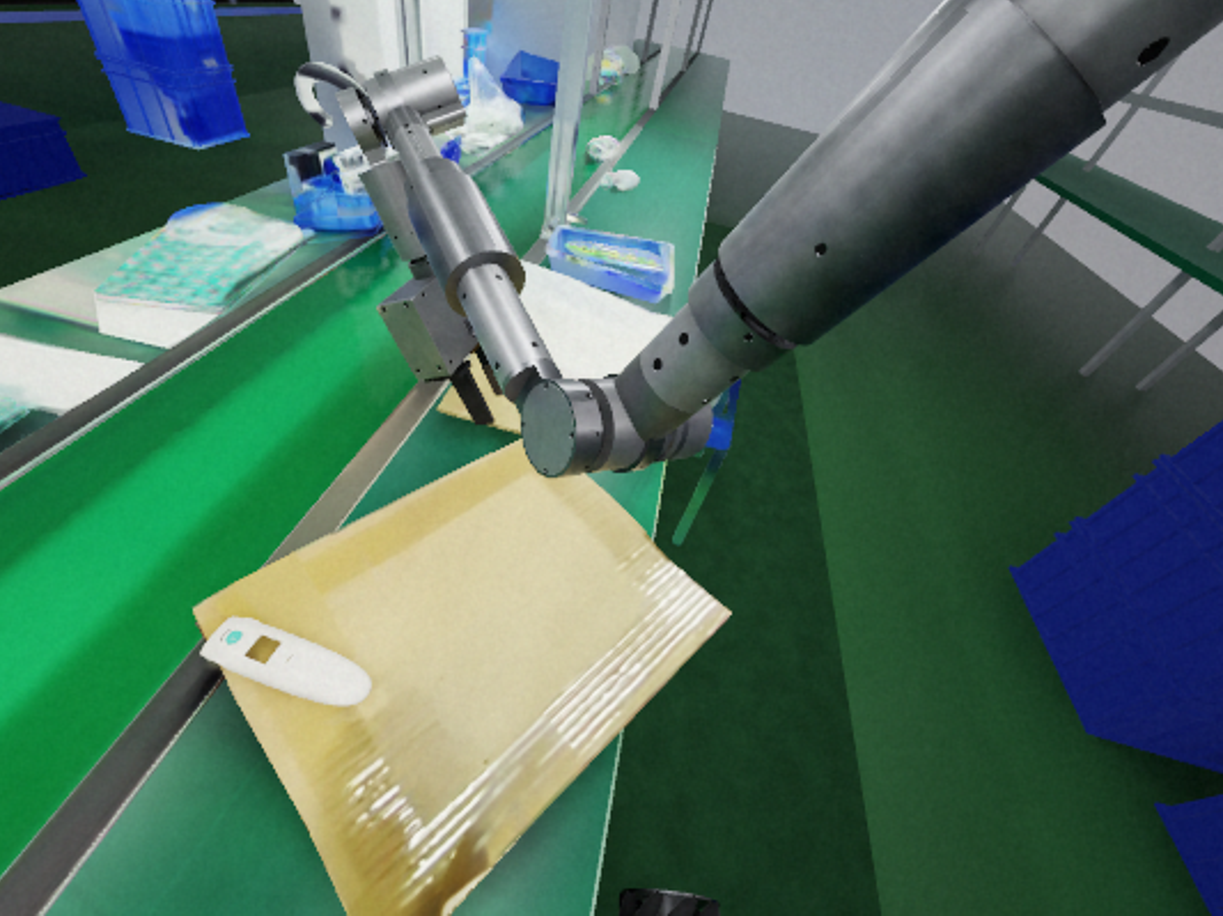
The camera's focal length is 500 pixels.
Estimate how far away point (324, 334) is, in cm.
81.3
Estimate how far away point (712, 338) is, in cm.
24.1
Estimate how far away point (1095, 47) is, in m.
0.142
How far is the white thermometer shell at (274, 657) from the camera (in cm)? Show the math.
Real span: about 13.6 cm
Edge pixels: (214, 633), (366, 694)
Span in pixels = sqrt((366 - 214)^2 + (694 - 633)^2) = 164 px
Distance = focal length * real span / span in pixels = 500 * 13.6 / 164 = 41.5 cm
